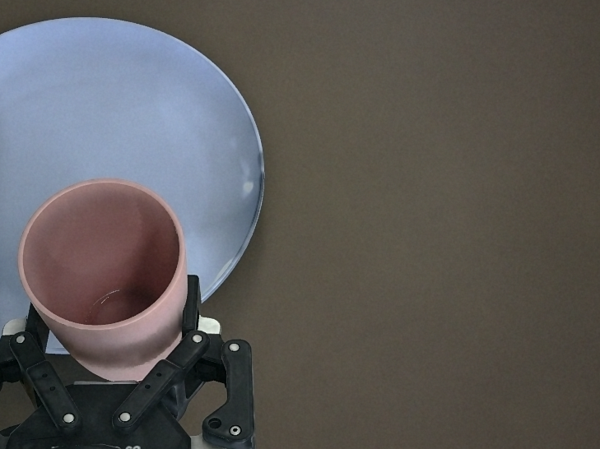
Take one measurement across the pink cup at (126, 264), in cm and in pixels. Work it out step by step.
True size ~ 7.8 cm
Endpoints: (47, 327), (179, 222)
Size in pixels = sqrt((179 - 47)**2 + (327 - 222)**2) = 169 px
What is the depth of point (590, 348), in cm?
80.6
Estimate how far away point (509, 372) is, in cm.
80.4
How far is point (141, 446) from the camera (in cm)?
64.7
